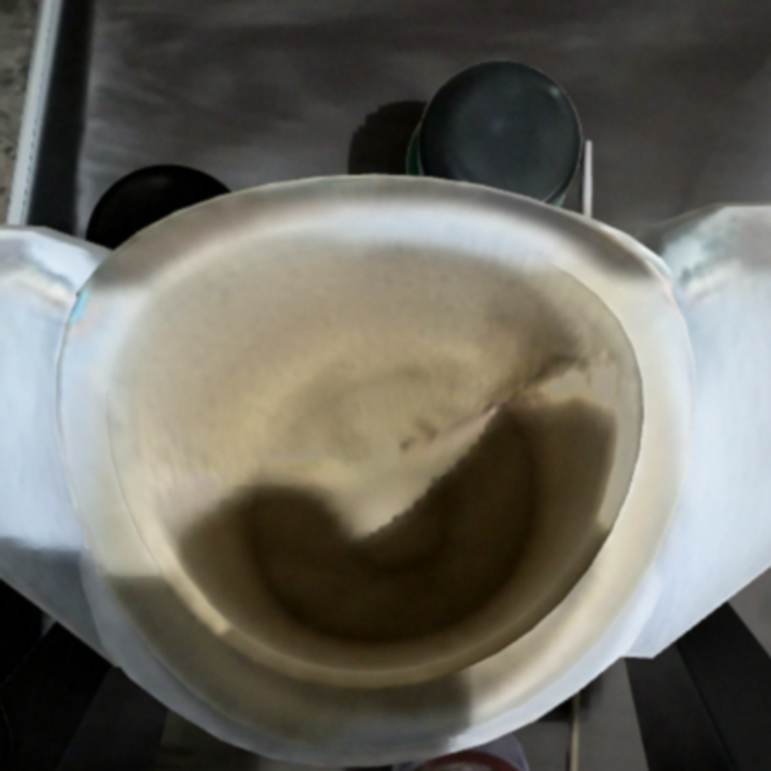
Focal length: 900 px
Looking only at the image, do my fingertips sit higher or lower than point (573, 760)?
higher
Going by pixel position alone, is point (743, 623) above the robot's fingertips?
no
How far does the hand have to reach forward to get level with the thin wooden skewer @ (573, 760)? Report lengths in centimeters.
2.1 cm
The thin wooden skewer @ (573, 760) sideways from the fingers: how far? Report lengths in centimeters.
4.4 cm right
